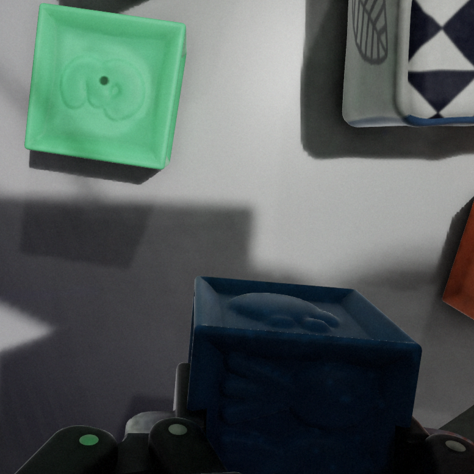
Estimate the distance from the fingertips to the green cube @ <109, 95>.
~120 mm
